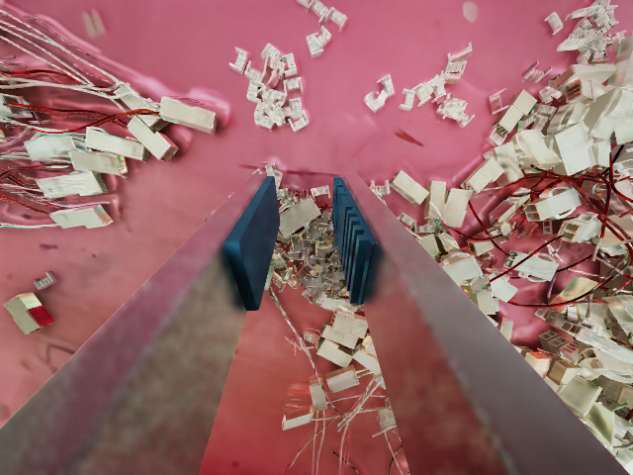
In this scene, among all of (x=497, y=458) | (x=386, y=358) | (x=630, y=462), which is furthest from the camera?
(x=630, y=462)

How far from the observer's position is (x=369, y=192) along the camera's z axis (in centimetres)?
5.6

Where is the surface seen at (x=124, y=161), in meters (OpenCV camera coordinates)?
(-0.118, -0.047, 0.115)

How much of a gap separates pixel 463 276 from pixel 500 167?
7.3 cm

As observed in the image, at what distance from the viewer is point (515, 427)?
1.4 centimetres

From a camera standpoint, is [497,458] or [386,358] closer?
[497,458]

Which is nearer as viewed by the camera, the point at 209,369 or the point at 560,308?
the point at 209,369

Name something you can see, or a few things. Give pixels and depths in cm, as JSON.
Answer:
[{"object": "socket housing", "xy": [510, 119], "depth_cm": 11.9}]

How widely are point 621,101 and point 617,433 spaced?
0.184m

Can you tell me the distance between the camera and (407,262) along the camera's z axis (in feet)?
0.097

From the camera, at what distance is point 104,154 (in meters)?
0.108

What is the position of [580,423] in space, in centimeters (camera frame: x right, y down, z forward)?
(2.0, 1.4, 1.4)

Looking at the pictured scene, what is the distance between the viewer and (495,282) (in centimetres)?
12.3

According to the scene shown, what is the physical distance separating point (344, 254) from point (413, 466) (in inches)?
1.56

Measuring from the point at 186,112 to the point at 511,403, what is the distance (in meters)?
0.150

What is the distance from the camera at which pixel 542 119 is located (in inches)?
4.67

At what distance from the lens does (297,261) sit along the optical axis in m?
0.121

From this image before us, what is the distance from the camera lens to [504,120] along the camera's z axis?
0.391ft
